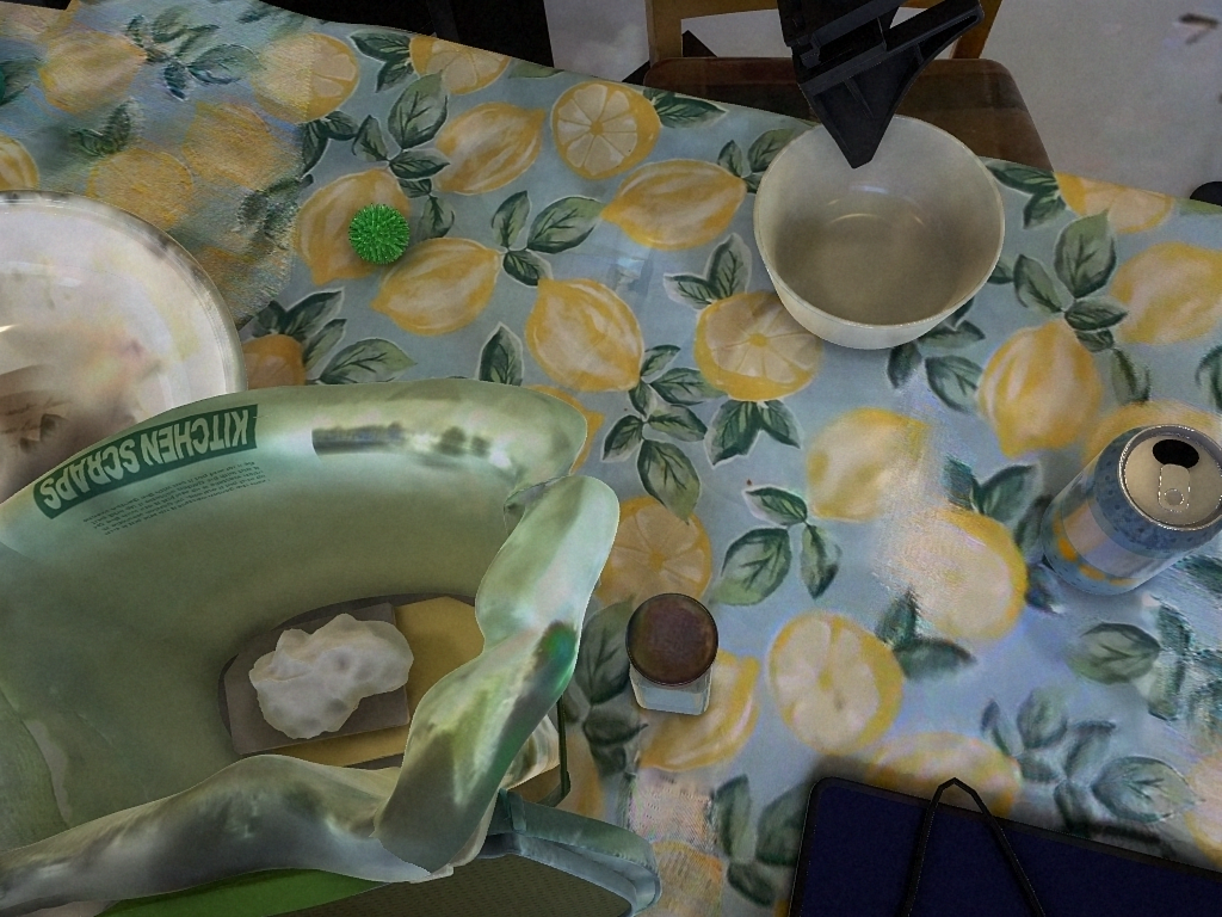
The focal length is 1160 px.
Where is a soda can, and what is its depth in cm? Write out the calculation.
Location: (1110, 545)
Edges: (1101, 451), (1172, 564)
Apparent size = sqrt((1172 - 1101)**2 + (564 - 451)**2) = 133 px
Real size ~ 6.7 cm
Distance = focal length * real size / apparent size = 1160 * 6.7 / 133 = 58.4 cm
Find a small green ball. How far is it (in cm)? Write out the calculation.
Location: (372, 237)
Edges: (349, 228), (408, 239)
Apparent size = sqrt((408 - 349)**2 + (239 - 228)**2) = 60 px
Real size ~ 3.8 cm
Distance = focal length * real size / apparent size = 1160 * 3.8 / 60 = 73.5 cm
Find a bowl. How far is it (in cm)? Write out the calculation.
Location: (864, 288)
Edges: (779, 296), (971, 151)
Apparent size = sqrt((971 - 779)**2 + (296 - 151)**2) = 241 px
Real size ~ 14.9 cm
Distance = focal length * real size / apparent size = 1160 * 14.9 / 241 = 71.7 cm
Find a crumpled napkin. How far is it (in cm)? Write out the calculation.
Location: (301, 696)
Edges: (258, 699), (409, 646)
Apparent size = sqrt((409 - 258)**2 + (699 - 646)**2) = 160 px
Real size ~ 8.3 cm
Distance = focal length * real size / apparent size = 1160 * 8.3 / 160 = 60.2 cm
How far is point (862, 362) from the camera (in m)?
0.72
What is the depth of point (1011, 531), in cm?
68.0
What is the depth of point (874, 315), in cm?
72.6
